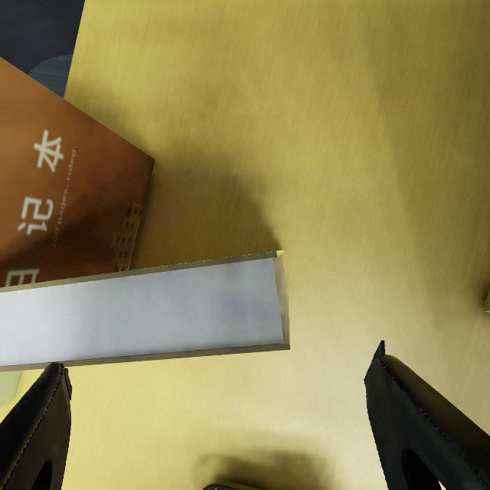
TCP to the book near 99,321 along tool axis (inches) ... 2.5
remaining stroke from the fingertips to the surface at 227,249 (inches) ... 11.2
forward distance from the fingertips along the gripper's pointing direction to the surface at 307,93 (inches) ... 14.3
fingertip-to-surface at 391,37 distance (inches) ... 16.6
